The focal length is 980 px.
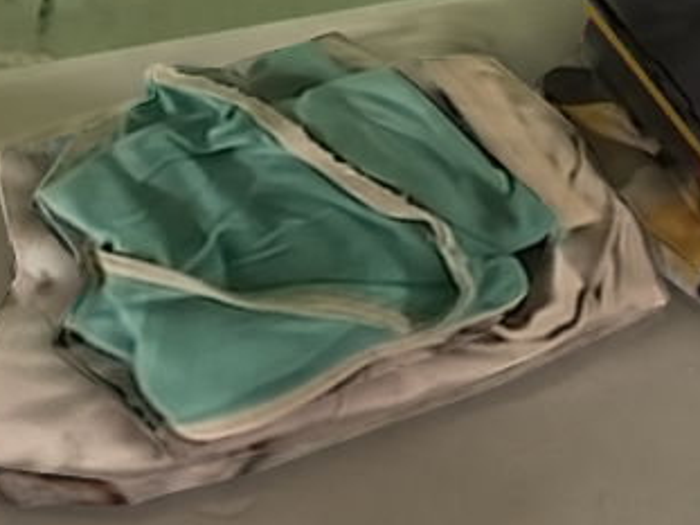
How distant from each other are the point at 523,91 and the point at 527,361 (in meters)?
0.132

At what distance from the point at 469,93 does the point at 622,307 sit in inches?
4.52

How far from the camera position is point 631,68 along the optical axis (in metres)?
0.432

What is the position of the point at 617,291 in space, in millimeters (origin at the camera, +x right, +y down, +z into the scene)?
(94, 11, 342)

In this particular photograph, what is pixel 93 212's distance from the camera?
34.3 cm

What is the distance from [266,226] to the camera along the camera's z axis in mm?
342

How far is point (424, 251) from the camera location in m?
0.337

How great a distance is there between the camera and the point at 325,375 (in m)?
0.303

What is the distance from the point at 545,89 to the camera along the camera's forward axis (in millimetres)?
432

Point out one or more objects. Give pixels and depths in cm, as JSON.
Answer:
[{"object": "folded teal garment", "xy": [273, 257], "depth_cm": 33.2}]

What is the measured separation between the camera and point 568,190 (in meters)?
0.369

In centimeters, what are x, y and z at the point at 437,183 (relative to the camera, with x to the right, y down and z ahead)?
(3.2, -2.7, 36.0)

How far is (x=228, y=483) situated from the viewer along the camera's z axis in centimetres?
31.0
